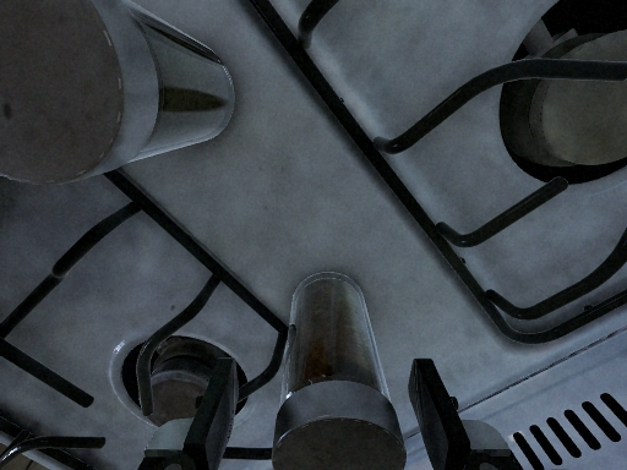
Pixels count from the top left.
Prompt: In this image, is the stove grate @ x=483, y=81 less than 30 cm from the tips of the fingers?
a. Yes b. No
Response: a

Prompt: can u tell if pixel x=167, y=382 is left or right of gripper
a. right b. left
Response: b

Prompt: in the cam frame, jaws up or down toward pixel x=167, y=382
a. up b. down
Response: b

Prompt: How far vertically does pixel x=114, y=405 sit from the gripper's forward line, in the gripper's own frame?
a. down: 13 cm b. up: 13 cm
Response: a

Prompt: How far is pixel x=167, y=382 beyond where the jaws currently end, along the gripper axis?
a. 6 cm b. 3 cm
Response: a

Prompt: To point directly at pixel x=64, y=261, which way does the arm need to shift in the wrist camera view, upward or downward?
a. down b. up
Response: b

Prompt: What direction, left or right, puts the gripper in line with pixel x=64, y=261?
a. right b. left
Response: b

Prompt: Pixel x=64, y=261 is how far from the camera?
a. 27 cm b. 8 cm c. 14 cm
Response: c

